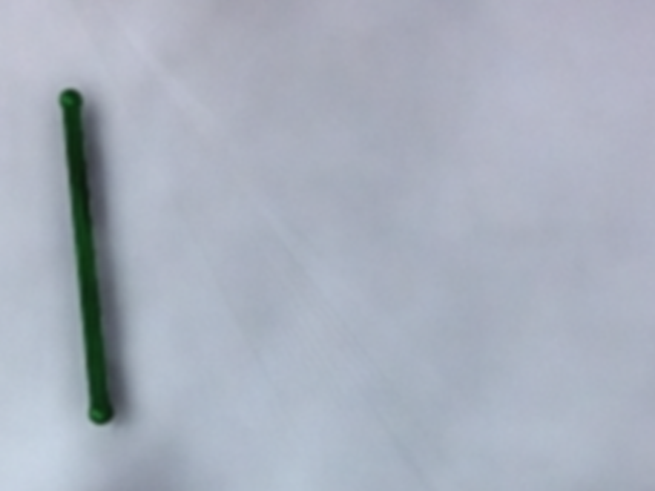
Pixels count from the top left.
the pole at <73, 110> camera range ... 17.1 cm
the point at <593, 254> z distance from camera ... 17.7 cm
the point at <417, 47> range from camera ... 18.7 cm
